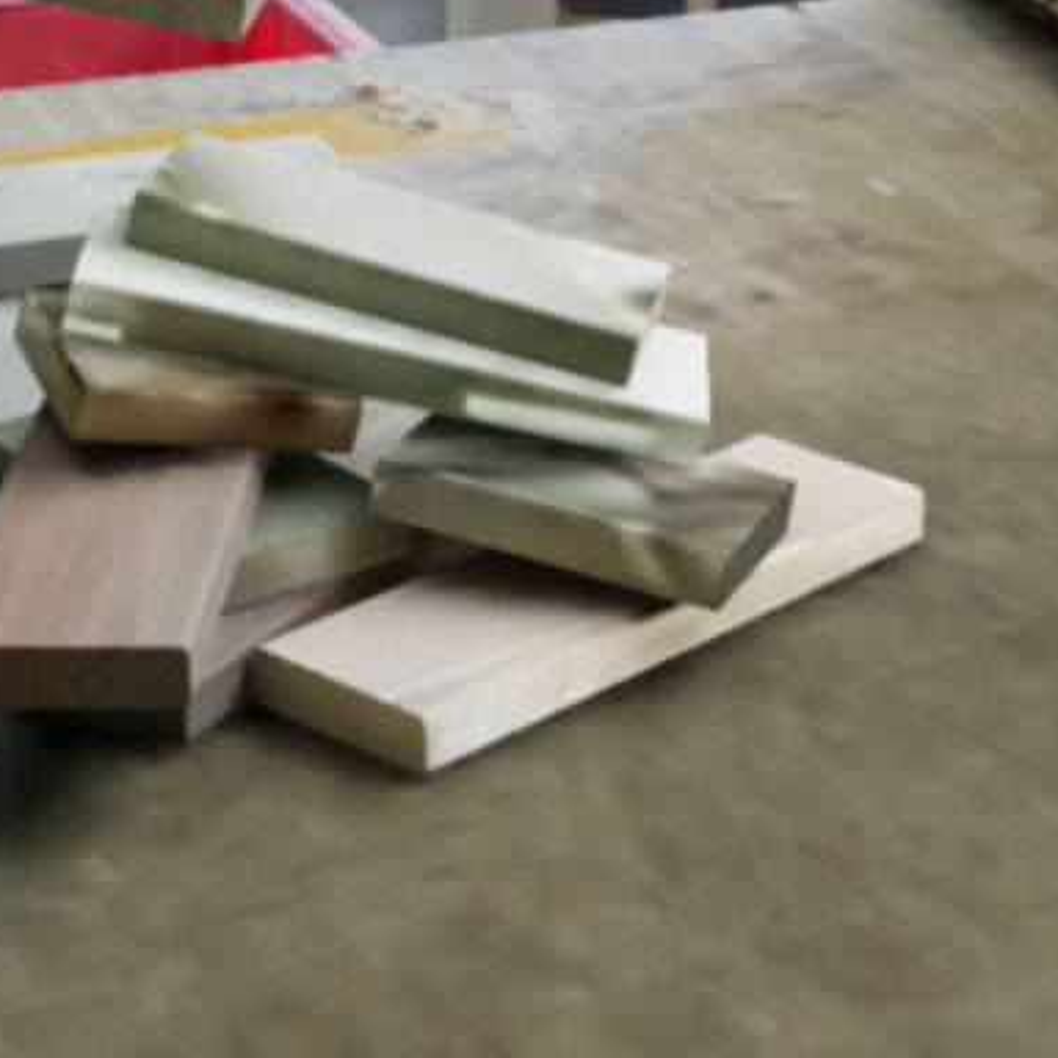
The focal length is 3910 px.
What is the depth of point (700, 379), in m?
0.810
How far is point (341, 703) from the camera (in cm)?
73.8
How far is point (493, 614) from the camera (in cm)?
76.6
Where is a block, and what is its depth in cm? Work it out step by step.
Pixel: (263, 194)
Edge pixels: (143, 184), (653, 328)
Size in pixels = sqrt((653 - 143)**2 + (328 - 184)**2) = 530 px
Real size ~ 10.7 cm
Distance from the camera = focal length * real size / size in pixels = 3910 * 10.7 / 530 = 78.9 cm
